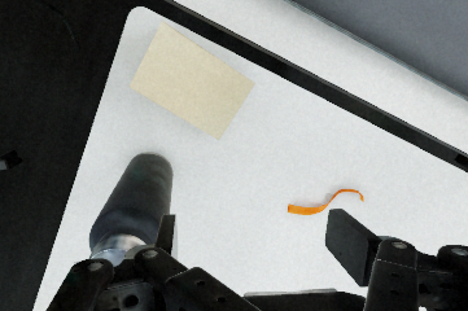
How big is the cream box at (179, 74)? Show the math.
True span ≈ 13.4 cm
Edge pixels: (145, 53), (237, 111)
Span in the image = √((237 − 145)² + (111 − 53)²) = 109 px
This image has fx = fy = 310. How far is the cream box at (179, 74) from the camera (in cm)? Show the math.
Depth = focal length × true span / span in the image = 310 × 13.4 / 109 = 38.1 cm
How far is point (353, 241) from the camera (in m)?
0.134
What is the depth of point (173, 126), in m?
0.464
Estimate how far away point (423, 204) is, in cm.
54.9
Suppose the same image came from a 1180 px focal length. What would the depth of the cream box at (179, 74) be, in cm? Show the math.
Depth = focal length × true span / span in the image = 1180 × 13.4 / 109 = 145.1 cm
